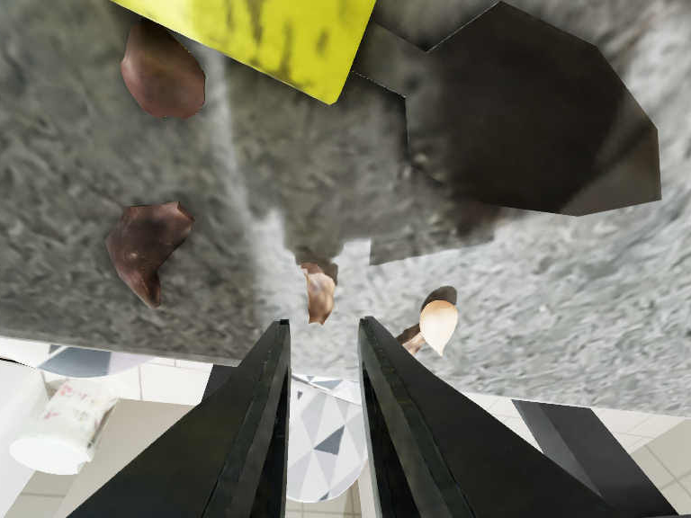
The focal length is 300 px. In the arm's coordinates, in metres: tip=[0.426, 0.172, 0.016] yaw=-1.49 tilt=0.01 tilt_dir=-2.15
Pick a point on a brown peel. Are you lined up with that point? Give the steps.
Brown peel: pixel (318, 302)
Spot straight below the gripper: (321, 285)
Gap right in the image: about -0.002 m
Gap up in the image: about -0.007 m
Image right, in the arm's axes = (cos(yaw), sin(yaw)) = (cos(-1.49), sin(-1.49)) = (0.081, -0.997)
Image up, in the arm's axes = (-sin(yaw), cos(yaw)) = (0.997, 0.081)
Move = gap right * image right + gap up * image up = -0.002 * (0.081, -0.997) + (-0.007) * (0.997, 0.081) = (-0.007, 0.001) m
Goal = tip + move = (0.426, 0.172) + (-0.007, 0.001) = (0.419, 0.173) m
Length of the move = sqrt((-0.007)^2 + 0.001^2) = 0.007 m
Lined up (within 0.02 m)? 0.007 < 0.02, so yes
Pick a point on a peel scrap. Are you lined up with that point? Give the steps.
Peel scrap: pixel (153, 245)
Spot straight below the gripper: (321, 285)
Gap right in the image: about -0.059 m
Gap up in the image: about 0.022 m
Image right, in the arm's axes = (cos(yaw), sin(yaw)) = (cos(-1.49), sin(-1.49)) = (0.081, -0.997)
Image up, in the arm's axes = (-sin(yaw), cos(yaw)) = (0.997, 0.081)
Move = gap right * image right + gap up * image up = -0.059 * (0.081, -0.997) + 0.022 * (0.997, 0.081) = (0.017, 0.061) m
Goal = tip + move = (0.426, 0.172) + (0.017, 0.061) = (0.443, 0.233) m
Length of the move = sqrt(0.017^2 + 0.061^2) = 0.063 m
Lined up (within 0.02 m)? 0.063 >= 0.02, so no
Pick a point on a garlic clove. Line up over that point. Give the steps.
Garlic clove: pixel (442, 317)
Spot straight below the gripper: (321, 285)
Gap right in the image: about 0.047 m
Gap up in the image: about -0.011 m
Image right, in the arm's axes = (cos(yaw), sin(yaw)) = (cos(-1.49), sin(-1.49)) = (0.081, -0.997)
Image up, in the arm's axes = (-sin(yaw), cos(yaw)) = (0.997, 0.081)
Move = gap right * image right + gap up * image up = 0.047 * (0.081, -0.997) + (-0.011) * (0.997, 0.081) = (-0.007, -0.048) m
Goal = tip + move = (0.426, 0.172) + (-0.007, -0.048) = (0.419, 0.124) m
Length of the move = sqrt((-0.007)^2 + (-0.048)^2) = 0.049 m
Lined up before moving (within 0.02 m)? 0.049 >= 0.02, so no
